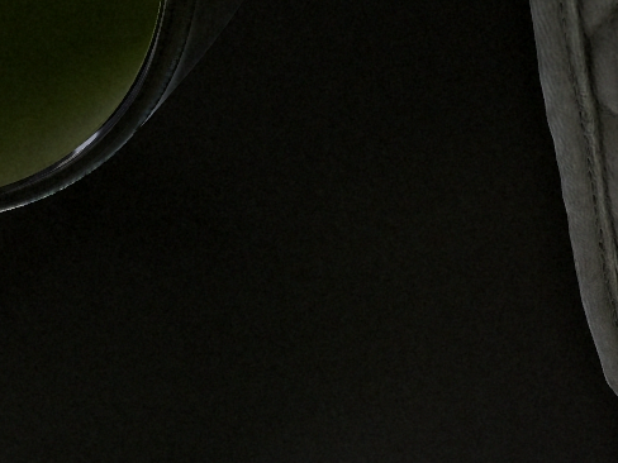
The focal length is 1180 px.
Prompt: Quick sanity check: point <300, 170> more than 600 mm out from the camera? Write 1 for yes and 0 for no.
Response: 0

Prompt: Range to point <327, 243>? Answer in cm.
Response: Depth: 29.4 cm.

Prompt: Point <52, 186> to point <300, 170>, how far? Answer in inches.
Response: My estimate is 5.5 in.

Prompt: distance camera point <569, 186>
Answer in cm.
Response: About 26.5 cm from the camera.

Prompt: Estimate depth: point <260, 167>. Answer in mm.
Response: Around 280 mm.

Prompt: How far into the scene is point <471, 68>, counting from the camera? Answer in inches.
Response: About 10.1 in from the camera.

